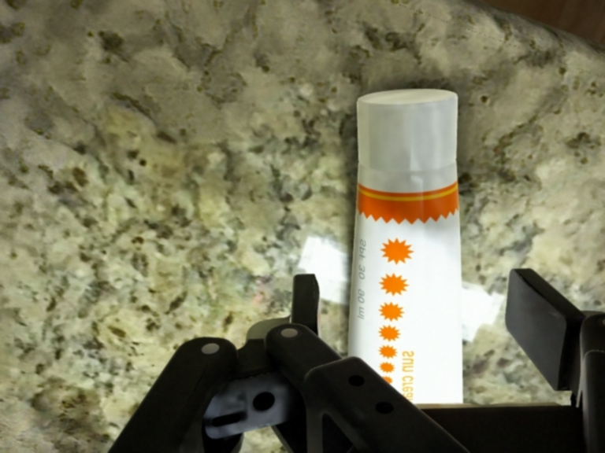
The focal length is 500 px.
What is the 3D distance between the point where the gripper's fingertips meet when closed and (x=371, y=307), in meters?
0.025

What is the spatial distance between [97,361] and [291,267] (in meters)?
0.097

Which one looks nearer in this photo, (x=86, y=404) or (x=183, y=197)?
(x=183, y=197)

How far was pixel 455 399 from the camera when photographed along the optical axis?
21.7cm

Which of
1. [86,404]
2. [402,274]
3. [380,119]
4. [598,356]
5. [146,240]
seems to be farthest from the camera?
[86,404]

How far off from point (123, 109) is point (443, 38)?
4.84 inches

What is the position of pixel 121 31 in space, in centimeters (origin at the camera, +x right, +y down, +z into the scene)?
(-6.6, -7.1, 18.4)

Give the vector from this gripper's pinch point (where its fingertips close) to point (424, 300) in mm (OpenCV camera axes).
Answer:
(10, 6, 15)

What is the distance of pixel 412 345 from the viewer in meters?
0.196

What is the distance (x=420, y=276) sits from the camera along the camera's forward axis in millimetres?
183

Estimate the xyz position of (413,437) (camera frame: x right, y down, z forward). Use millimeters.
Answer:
(17, 33, 79)

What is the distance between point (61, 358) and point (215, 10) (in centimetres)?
16.0

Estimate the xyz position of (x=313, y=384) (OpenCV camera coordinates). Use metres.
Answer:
(0.002, 0.031, 0.098)

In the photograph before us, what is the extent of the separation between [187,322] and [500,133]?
15.0cm

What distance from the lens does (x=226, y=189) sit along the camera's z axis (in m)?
0.201

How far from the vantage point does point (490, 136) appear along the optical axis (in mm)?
197

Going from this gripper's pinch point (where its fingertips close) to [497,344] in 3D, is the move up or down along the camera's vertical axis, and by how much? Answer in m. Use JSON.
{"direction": "down", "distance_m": 0.031}

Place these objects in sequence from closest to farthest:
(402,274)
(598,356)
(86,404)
(598,356), (402,274), (86,404)

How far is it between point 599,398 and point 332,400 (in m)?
0.047

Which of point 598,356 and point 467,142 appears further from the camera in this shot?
point 467,142

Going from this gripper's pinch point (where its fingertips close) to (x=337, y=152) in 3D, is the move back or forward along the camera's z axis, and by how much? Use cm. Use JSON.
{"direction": "forward", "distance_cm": 2.5}

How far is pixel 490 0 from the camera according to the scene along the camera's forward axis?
3.115 feet

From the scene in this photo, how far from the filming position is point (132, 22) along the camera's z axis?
0.601 feet

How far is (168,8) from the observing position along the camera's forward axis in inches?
7.16

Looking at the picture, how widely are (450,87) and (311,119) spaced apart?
54 mm

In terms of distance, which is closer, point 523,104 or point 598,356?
point 598,356

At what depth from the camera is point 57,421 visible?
0.232 metres
